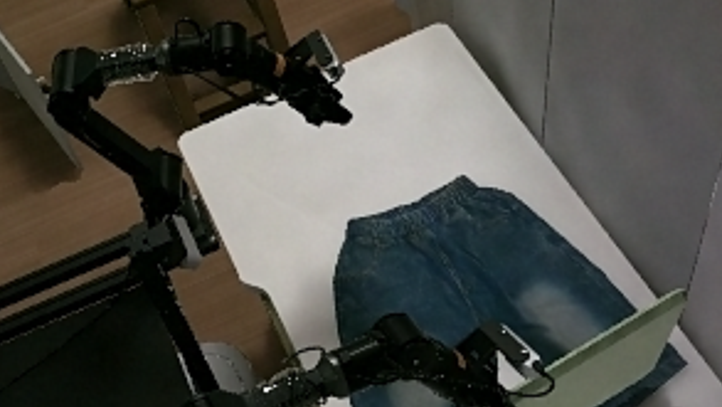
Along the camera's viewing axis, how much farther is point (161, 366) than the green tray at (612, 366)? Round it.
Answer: 0.3 metres.
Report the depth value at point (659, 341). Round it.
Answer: 1.6 metres.
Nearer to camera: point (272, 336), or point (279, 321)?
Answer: Point (279, 321).
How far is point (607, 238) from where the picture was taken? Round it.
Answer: 1.9 metres.
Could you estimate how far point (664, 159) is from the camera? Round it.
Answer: 1.6 metres.
